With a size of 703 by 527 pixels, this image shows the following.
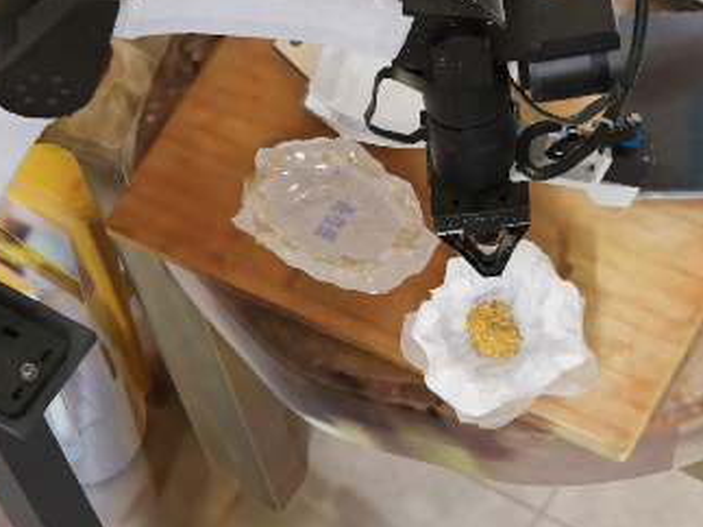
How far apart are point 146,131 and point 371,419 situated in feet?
0.968

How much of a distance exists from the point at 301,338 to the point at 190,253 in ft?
0.357

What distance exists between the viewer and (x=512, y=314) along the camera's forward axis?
163.3 cm

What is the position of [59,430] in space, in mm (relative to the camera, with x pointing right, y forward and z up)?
(-293, 2357, -168)

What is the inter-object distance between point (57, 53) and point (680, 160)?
535 mm

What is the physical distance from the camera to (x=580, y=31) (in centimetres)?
145.5

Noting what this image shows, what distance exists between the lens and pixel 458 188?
154.8 cm

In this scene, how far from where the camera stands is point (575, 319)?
1624 millimetres

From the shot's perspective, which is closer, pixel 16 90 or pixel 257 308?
pixel 16 90

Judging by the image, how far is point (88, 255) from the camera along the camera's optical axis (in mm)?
2348

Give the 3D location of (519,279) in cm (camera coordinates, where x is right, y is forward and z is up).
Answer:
(11.6, 164.7, -1.1)

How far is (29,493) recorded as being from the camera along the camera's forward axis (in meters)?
1.924

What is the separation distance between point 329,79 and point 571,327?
28.7cm

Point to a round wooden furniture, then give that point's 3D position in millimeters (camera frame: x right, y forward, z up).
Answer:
(691, 427), at (237, 1659, -115)

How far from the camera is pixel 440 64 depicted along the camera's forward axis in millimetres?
1428

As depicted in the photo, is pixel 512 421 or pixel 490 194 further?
pixel 512 421

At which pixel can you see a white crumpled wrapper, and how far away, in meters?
(525, 279), 1.643 meters

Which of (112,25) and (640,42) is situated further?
(640,42)

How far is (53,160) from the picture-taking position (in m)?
2.300
